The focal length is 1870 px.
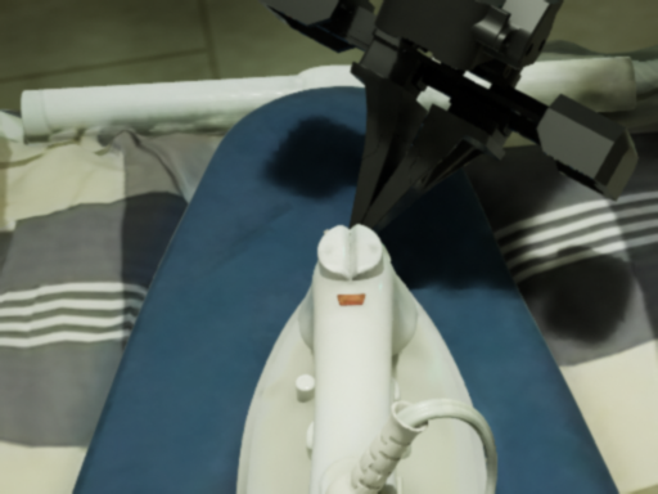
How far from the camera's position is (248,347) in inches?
35.34

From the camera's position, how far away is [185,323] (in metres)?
0.910

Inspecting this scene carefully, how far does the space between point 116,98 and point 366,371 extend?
1.313ft

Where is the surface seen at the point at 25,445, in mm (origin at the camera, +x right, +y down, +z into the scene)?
(-143, 94, 880)

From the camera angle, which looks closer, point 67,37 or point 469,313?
point 469,313

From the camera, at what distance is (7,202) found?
102.2 cm

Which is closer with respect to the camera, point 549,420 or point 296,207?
point 549,420

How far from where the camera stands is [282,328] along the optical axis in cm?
90.5

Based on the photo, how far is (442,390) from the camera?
32.68 inches

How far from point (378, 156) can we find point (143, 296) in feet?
0.529

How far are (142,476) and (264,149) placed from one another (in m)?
0.212

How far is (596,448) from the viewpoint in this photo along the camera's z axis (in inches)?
33.77

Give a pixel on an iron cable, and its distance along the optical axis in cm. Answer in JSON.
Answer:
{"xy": [386, 458], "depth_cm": 67.1}

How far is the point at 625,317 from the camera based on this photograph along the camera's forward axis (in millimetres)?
915

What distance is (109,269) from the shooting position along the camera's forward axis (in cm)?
95.4

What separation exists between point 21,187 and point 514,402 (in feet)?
1.074

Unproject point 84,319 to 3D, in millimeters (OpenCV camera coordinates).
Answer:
(-122, 36, 931)

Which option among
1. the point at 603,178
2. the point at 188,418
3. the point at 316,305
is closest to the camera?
the point at 316,305
